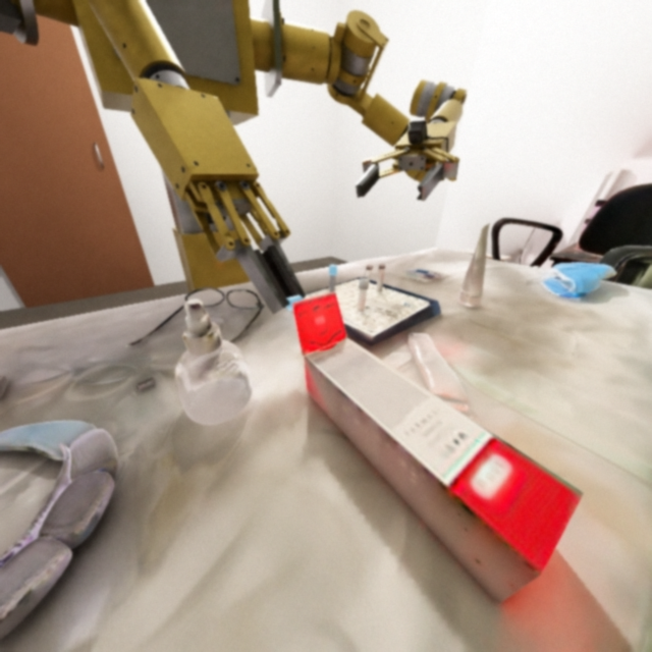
Let me know the depth of the plastic wrapper at pixel x=426, y=357.
A. 325 millimeters B. 676 millimeters
-> A.
Can you tell how far the clear bottle at pixel x=217, y=380 is from the camera?
A. 216 millimeters B. 81 millimeters C. 50 millimeters D. 133 millimeters
-> A.
What's the depth to the dark blue tray at pixel x=414, y=321?
A. 406 millimeters B. 1197 millimeters C. 2056 millimeters D. 698 millimeters
-> A.
camera to the surface at x=95, y=500 longer than camera to the surface at x=82, y=386?
A. No B. Yes
-> A.
I'd like the distance from the camera to the surface at x=106, y=638.
A. 127 millimeters B. 210 millimeters
-> A.
